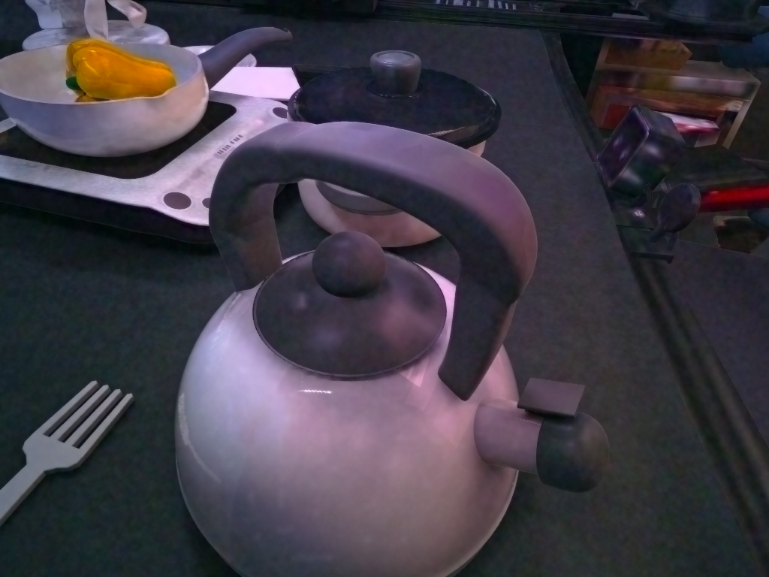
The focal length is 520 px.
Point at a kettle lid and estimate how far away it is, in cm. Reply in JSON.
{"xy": [393, 301], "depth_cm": 14.7}
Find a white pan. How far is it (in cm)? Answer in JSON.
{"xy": [110, 125], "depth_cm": 26.9}
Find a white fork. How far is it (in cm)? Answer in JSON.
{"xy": [53, 455], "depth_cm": 18.7}
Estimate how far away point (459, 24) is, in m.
0.691
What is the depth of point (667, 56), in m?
0.943
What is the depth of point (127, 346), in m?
0.233
